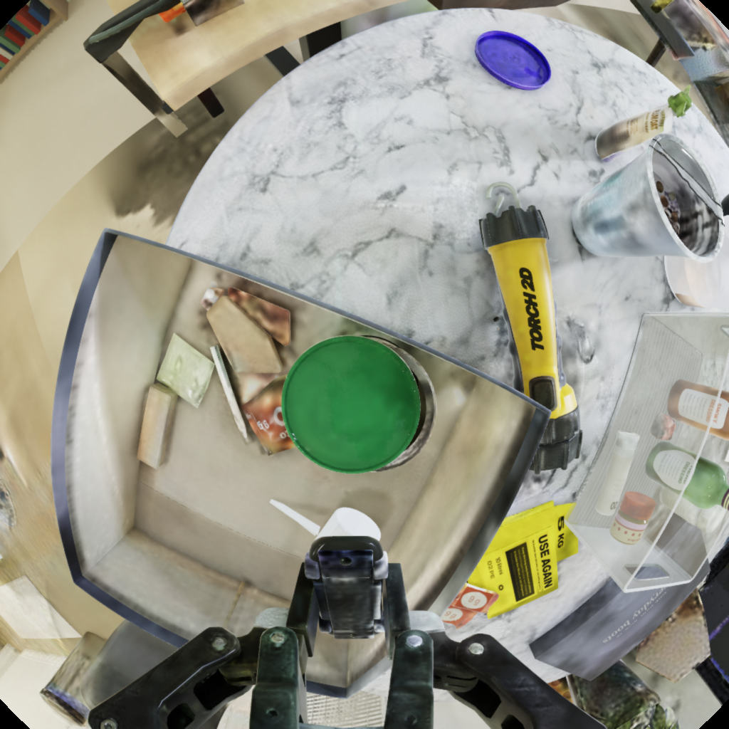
You're trying to reach the grey tumbler near [601, 222]. Move left or right? Right
From the tips of the fingers, how far forward along the approach axis is the light green sachet near [176, 374] (inches)? No need to be exact. Write numbers in words. Six inches
How far off are the gripper fingertips from the green round lid near [334, 410] (inches)? No need to be exact. Write numbers in words. Four inches
What vertical correction in the tool frame aligns the tool tip with the grey tumbler near [601, 222] (inches)? No need to be exact. Write numbers in words. Eight inches up
What is the depth gap between the gripper fingertips and the grey tumbler near [601, 222], along the approach direction only (inches)? No need to be exact. Write numbers in words. Five inches
